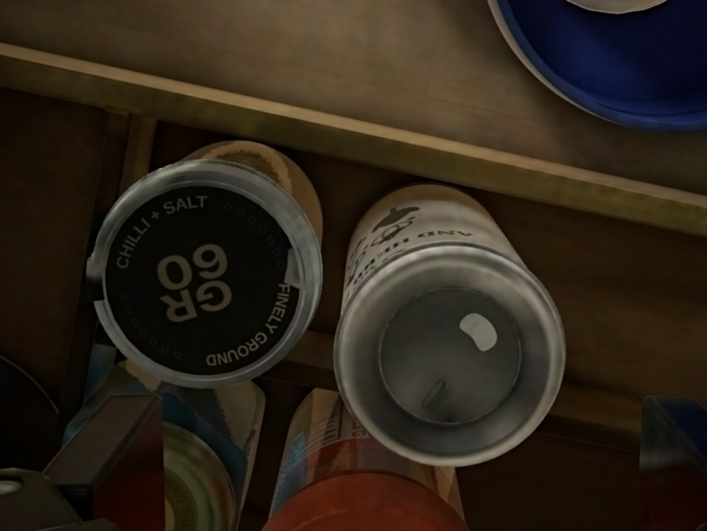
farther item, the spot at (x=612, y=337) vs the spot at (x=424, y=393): the spot at (x=612, y=337)
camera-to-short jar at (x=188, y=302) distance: 26.0 cm
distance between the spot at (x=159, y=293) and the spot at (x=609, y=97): 15.9 cm
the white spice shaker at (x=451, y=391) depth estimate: 24.2 cm
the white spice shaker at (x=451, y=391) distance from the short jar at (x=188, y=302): 6.6 cm
